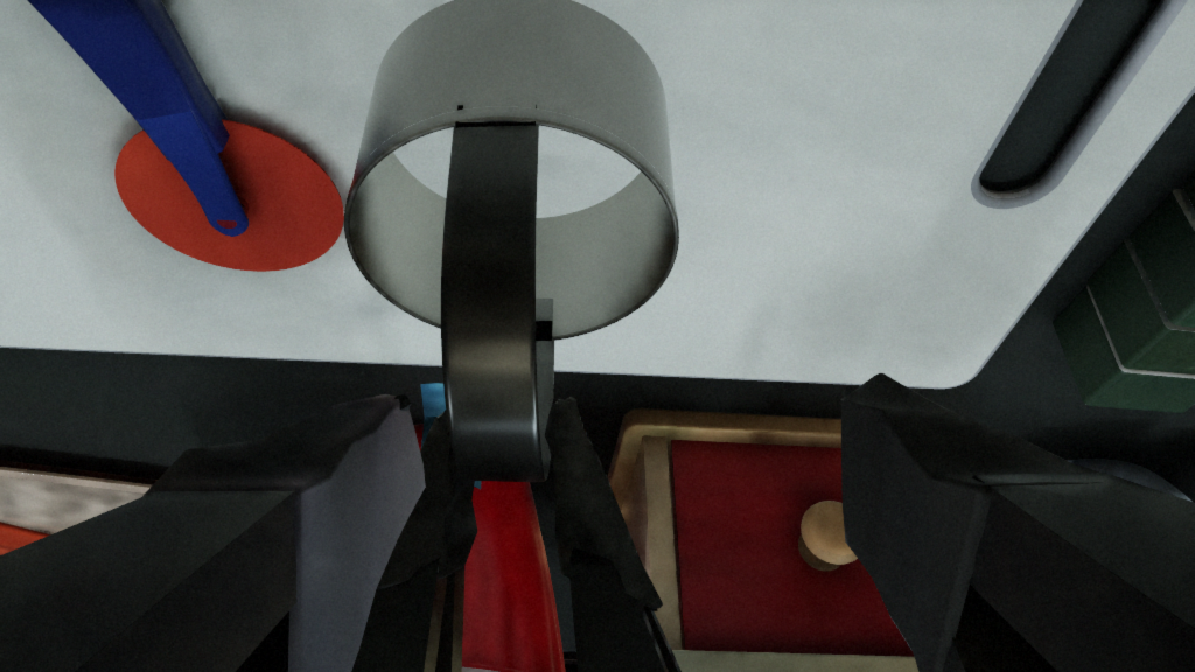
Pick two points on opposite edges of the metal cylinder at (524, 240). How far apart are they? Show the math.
Physical span ≈ 5.8 cm
Endpoints: (346, 240), (678, 240)
Apparent span = 678 - 346 = 332 px
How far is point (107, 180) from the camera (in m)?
0.252
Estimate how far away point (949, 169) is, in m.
0.251
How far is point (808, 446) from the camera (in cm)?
36.9
